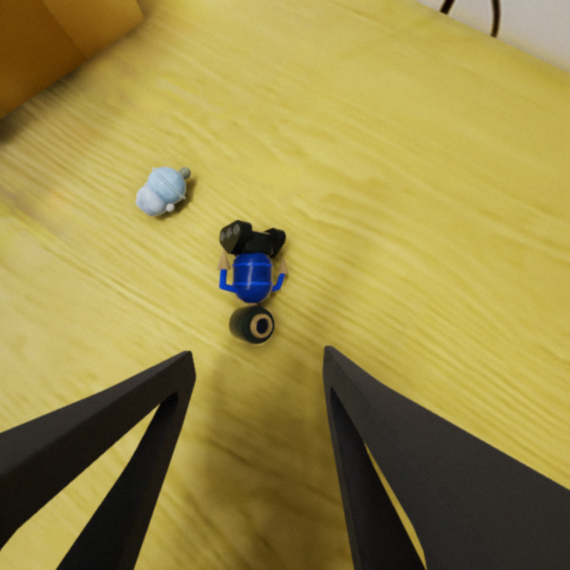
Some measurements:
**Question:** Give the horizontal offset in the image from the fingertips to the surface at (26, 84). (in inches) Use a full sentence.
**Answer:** To line the gripper up with the surface at (26, 84), it needs to move 6.5 in to the left.

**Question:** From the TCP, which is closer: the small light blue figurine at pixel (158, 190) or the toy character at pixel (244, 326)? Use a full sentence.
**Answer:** The jaws are nearer to one of the small light blue figurine at pixel (158, 190) and the toy character at pixel (244, 326), namely the toy character.

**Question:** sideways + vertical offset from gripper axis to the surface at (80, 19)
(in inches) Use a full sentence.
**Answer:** The end effector points straight at the surface at (80, 19) after shifting 4.9 in to the left and 6.6 in up.

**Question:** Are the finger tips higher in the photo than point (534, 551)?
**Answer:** Yes.

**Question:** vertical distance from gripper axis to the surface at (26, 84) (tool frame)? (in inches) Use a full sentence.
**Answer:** The vertical component of the surface at (26, 84)'s offset from the gripper axis, in the wrist image, is 5.2 in up.

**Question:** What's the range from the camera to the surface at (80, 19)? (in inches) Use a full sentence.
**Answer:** The camera sees the surface at (80, 19) at a depth of 5.9 in.

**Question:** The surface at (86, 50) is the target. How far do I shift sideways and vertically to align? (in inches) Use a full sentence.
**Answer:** Aiming the tool tip at the surface at (86, 50) without moving forward requires 5.1 in to the left and 6.2 in up.

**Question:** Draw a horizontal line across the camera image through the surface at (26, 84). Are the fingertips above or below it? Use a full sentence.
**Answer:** In the camera image, the fingertips are below the surface at (26, 84).

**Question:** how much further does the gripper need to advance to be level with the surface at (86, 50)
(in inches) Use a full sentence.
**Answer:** The surface at (86, 50) lies ahead of the gripper tips, along the gripper axis, by 5.5 in.

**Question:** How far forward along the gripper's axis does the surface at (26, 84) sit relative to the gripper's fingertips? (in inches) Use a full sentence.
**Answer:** The axial distance from the jaws to the surface at (26, 84) is 4.8 in.

